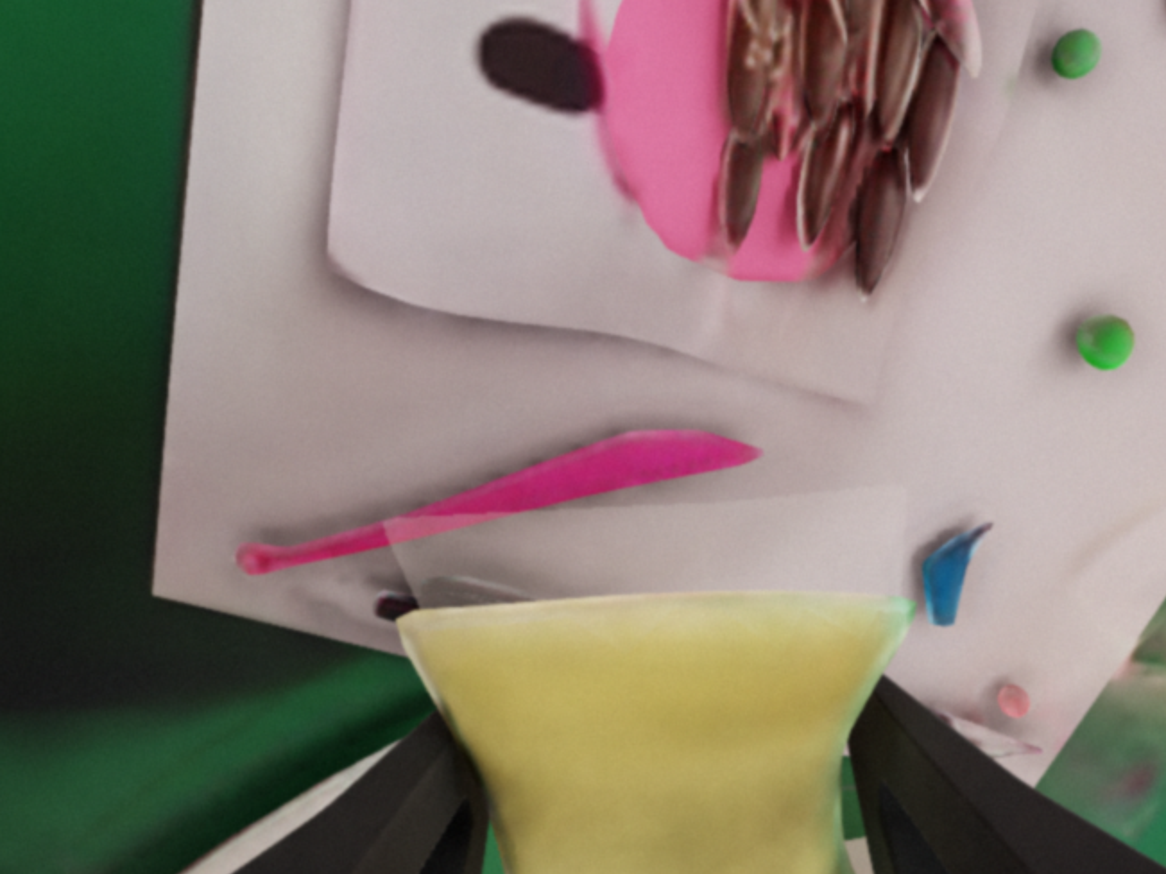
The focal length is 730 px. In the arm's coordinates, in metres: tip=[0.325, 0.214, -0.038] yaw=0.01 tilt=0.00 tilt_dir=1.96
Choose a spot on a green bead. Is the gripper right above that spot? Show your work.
Green bead: at (1104, 337)
Spot straight below the gripper: (667, 523)
Offset right in the picture ≈ 0.080 m
Offset up in the picture ≈ 0.041 m
Picture right, in the arm's axes = (cos(yaw), sin(yaw)) = (cos(0.01), sin(0.01)) = (1.000, 0.010)
Picture up, in the arm's axes = (-sin(yaw), cos(yaw)) = (-0.010, 1.000)
Move = offset right × picture right + offset up × picture up = 0.080 × (1.000, 0.010) + 0.041 × (-0.010, 1.000) = (0.080, 0.042) m
Goal = tip + move = (0.325, 0.214) + (0.080, 0.042) = (0.405, 0.256) m
Distance to move = √(0.080² + 0.042²) = 0.090 m
Lined up (within 0.02 m)? 0.090 ≥ 0.02, so no
